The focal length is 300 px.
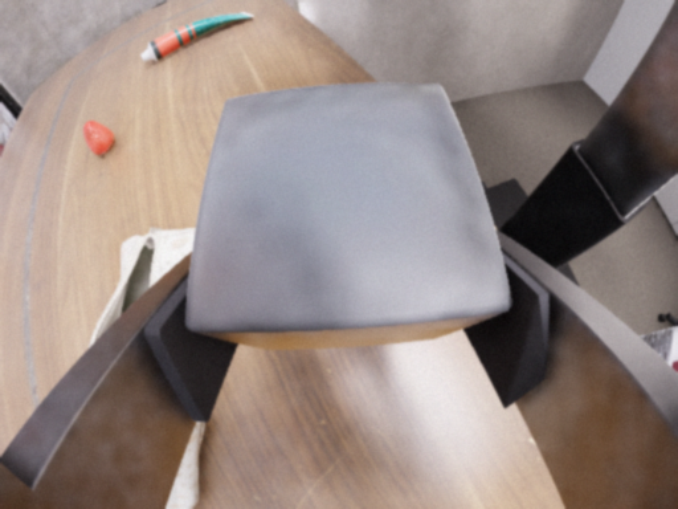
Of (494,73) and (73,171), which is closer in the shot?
(73,171)

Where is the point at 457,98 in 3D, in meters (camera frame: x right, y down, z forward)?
(0.668, -0.877, 1.414)

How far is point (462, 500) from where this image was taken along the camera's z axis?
135 millimetres

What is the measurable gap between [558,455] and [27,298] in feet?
1.41

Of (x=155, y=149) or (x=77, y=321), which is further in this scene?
(x=155, y=149)

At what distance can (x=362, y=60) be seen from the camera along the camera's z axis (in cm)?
99.6

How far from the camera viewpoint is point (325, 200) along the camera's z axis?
1.97 inches

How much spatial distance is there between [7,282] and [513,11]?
74.96 inches

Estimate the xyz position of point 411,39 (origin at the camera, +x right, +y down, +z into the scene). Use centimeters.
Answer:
(29.6, -88.4, 96.5)

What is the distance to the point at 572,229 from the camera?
1.195ft

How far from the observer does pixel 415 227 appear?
0.05 meters

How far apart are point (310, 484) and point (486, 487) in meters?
0.12

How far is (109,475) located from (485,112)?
1.84 meters

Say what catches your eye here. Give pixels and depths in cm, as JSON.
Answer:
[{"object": "gray block", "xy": [282, 226], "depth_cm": 4.9}]

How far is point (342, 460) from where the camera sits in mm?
153

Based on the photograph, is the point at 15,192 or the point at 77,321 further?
the point at 15,192

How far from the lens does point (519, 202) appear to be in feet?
2.91

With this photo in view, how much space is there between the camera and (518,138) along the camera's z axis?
1.33 meters
